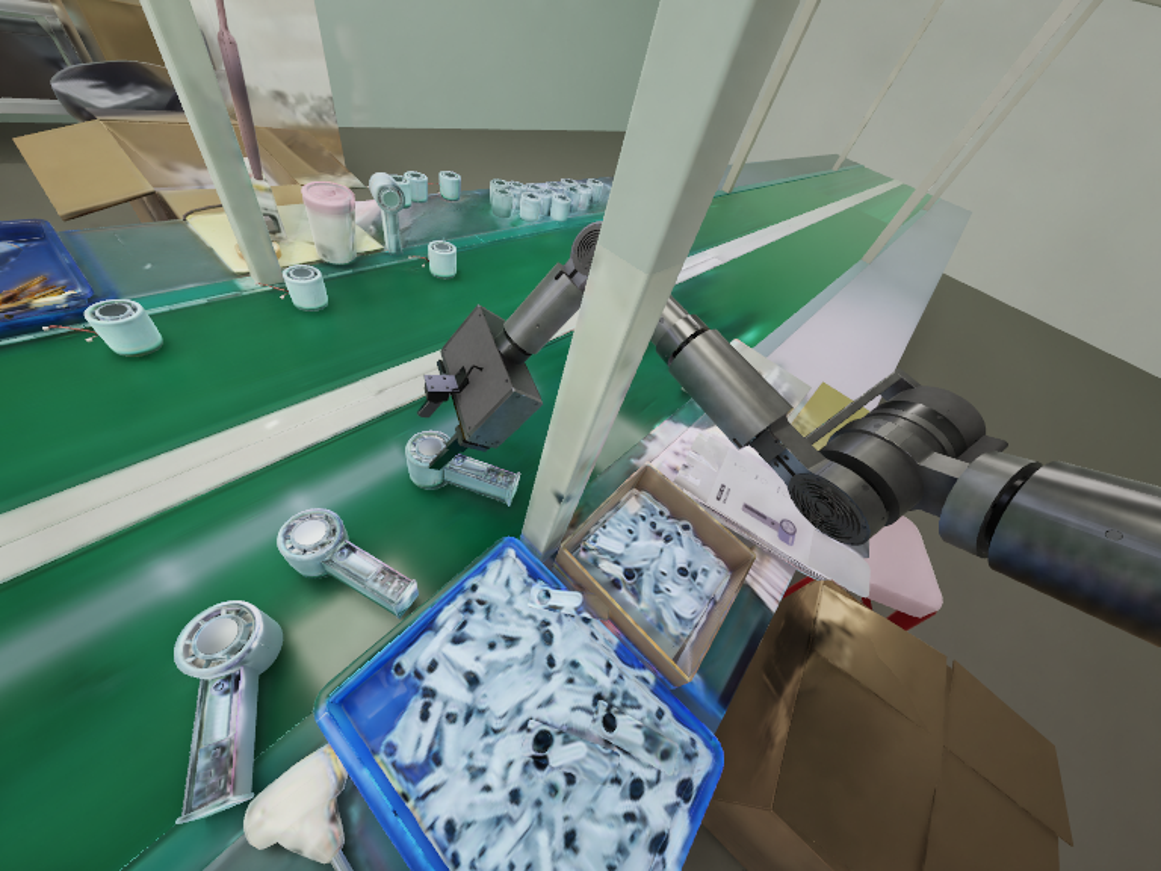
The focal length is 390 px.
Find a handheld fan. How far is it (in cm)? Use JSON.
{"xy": [419, 469], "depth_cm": 50.7}
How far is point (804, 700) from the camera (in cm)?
68.1
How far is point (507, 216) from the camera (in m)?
1.157
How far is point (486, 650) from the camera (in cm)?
39.7
